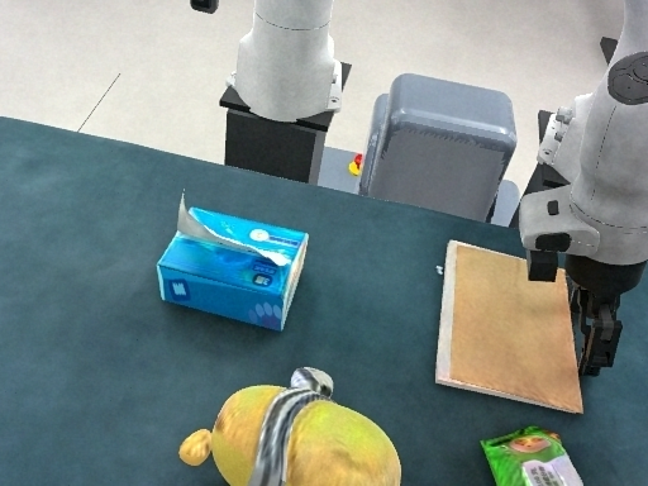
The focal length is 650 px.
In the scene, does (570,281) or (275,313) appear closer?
(275,313)

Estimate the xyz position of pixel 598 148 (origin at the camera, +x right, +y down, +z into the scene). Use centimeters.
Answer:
(23.1, -7.9, 54.7)

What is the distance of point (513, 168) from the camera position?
229.0 centimetres

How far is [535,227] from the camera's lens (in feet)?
2.02

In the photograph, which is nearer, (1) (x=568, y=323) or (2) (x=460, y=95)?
(1) (x=568, y=323)

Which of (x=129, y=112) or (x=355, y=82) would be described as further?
(x=355, y=82)

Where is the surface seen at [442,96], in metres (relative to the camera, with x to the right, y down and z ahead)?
(0.190, -0.235, 1.044)

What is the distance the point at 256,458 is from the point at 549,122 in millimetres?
800

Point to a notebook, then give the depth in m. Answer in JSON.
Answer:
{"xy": [484, 355], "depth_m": 0.702}

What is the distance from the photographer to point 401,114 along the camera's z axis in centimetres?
100.0

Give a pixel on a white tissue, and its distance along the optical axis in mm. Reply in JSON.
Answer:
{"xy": [191, 223], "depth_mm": 677}

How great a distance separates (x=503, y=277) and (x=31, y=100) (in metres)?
1.90

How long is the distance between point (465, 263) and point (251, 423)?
385 mm

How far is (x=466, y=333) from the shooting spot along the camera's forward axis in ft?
2.36

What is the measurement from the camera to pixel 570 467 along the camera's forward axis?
0.59 m

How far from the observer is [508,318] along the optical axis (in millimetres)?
746

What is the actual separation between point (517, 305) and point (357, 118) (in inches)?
67.09

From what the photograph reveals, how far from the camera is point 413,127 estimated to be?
100.0 cm

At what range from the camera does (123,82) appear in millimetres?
2323
